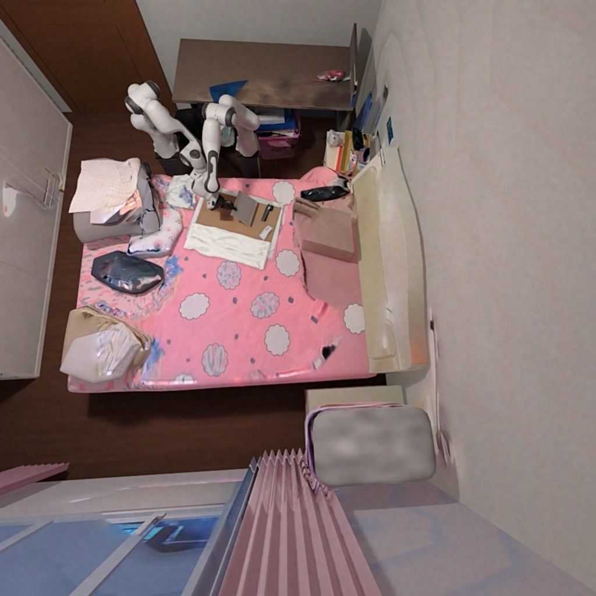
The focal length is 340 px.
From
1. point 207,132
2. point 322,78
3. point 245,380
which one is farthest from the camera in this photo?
point 322,78

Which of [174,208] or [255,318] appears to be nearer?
[255,318]

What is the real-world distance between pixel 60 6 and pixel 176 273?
2.066 metres

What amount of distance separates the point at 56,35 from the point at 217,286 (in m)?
2.310

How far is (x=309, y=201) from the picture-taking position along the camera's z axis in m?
2.389

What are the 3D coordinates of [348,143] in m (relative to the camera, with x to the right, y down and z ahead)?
(0.417, -1.265, 2.778)

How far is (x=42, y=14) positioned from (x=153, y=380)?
9.037ft

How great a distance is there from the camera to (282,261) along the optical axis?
2495mm

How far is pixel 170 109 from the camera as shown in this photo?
3.321m

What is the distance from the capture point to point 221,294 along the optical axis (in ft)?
7.871

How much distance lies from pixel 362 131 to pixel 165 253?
1873 millimetres

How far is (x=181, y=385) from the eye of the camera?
2205 mm

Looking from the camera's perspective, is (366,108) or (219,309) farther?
(366,108)

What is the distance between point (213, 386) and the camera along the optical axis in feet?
7.350

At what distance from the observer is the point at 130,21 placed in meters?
2.529

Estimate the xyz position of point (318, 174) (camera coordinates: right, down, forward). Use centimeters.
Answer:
(16.4, -97.9, 268.6)

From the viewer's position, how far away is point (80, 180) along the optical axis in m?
2.284
